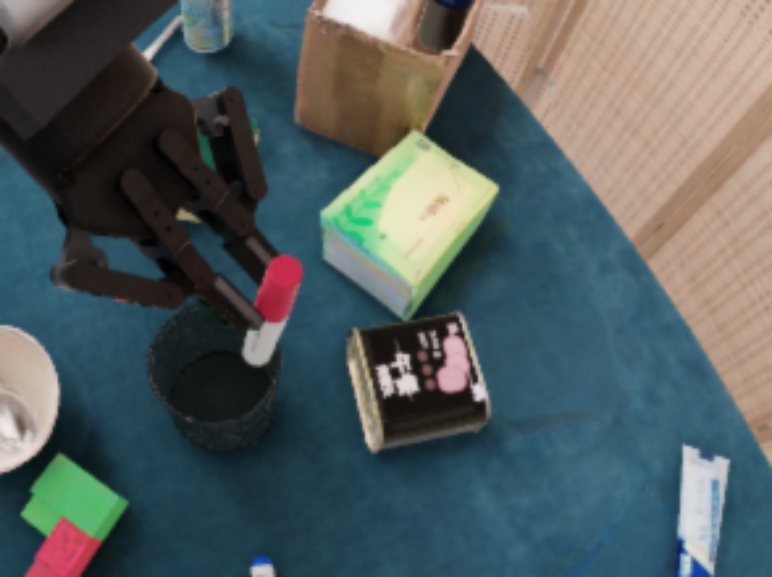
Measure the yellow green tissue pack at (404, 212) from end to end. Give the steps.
True size ≈ 14.0 cm
Opposite edges: (354, 280), (447, 155)
Apparent size = sqrt((447 - 354)^2 + (280 - 155)^2) = 156 px
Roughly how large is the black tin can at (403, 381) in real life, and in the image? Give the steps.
True size ≈ 10.0 cm
Opposite edges: (354, 392), (477, 366)
Apparent size = sqrt((477 - 354)^2 + (392 - 366)^2) = 126 px
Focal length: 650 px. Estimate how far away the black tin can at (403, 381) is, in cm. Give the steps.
Distance = focal length * true size / apparent size = 650 * 10.0 / 126 = 51.6 cm
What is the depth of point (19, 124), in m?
0.20
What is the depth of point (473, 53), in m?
0.71
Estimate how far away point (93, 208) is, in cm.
26.6
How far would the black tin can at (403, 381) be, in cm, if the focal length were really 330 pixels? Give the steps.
Distance = focal length * true size / apparent size = 330 * 10.0 / 126 = 26.2 cm
